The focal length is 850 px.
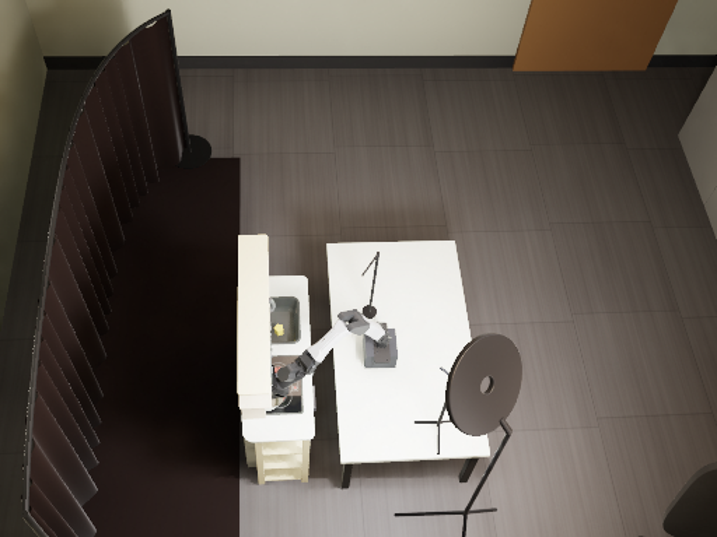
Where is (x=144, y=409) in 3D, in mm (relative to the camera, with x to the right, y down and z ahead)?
(-1025, 676, 4098)

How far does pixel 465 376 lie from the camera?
2.636m

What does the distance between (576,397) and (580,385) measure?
77mm

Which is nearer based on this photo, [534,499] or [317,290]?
[534,499]

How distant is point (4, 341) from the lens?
425.2 centimetres

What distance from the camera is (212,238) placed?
4671 millimetres

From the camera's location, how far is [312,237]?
15.513 ft

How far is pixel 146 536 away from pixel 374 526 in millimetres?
1014

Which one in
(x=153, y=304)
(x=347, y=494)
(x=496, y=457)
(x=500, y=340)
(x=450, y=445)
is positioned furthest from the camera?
(x=153, y=304)

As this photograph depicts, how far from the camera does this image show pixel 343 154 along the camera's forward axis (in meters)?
5.074

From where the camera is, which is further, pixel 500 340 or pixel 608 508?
pixel 608 508

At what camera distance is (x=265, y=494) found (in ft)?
12.841

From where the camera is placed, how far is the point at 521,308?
456.1cm

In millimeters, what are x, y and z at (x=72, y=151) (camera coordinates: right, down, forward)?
(-1230, -502, 3666)

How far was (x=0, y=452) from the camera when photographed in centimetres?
394.1

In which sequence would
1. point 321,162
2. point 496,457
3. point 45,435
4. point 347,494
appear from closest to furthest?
1. point 496,457
2. point 45,435
3. point 347,494
4. point 321,162

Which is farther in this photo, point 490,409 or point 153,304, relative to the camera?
point 153,304

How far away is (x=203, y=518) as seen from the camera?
383.0cm

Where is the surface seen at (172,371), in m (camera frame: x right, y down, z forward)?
(-0.917, 0.509, 4.217)

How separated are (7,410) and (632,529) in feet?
9.773

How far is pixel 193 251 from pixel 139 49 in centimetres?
108.8

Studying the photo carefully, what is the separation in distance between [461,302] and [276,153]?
163.4 cm

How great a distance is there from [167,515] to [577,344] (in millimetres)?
2216
